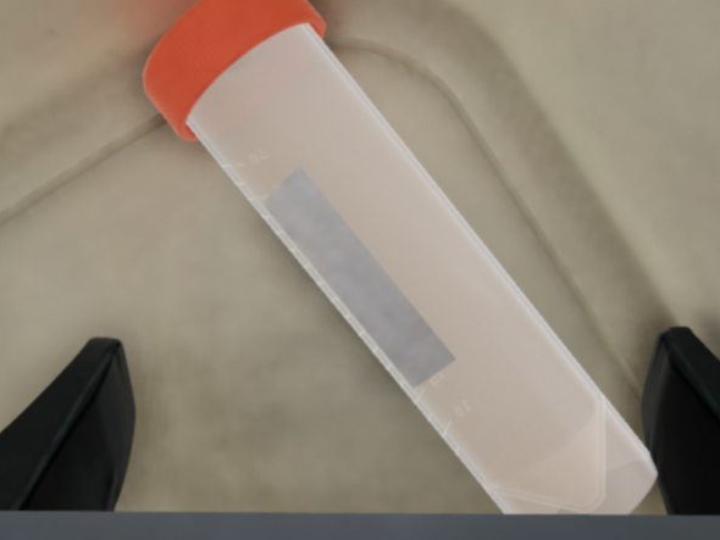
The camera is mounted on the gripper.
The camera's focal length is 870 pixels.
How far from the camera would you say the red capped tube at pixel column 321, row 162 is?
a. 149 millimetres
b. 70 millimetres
a. 149 millimetres
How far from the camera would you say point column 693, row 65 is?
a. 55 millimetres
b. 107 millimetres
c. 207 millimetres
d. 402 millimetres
b. 107 millimetres
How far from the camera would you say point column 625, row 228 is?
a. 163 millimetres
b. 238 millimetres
a. 163 millimetres
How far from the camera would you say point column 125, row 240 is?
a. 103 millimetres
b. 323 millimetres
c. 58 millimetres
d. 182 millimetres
d. 182 millimetres
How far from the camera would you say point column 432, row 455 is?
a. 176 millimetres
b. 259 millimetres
a. 176 millimetres
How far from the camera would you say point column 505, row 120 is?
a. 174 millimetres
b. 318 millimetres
a. 174 millimetres
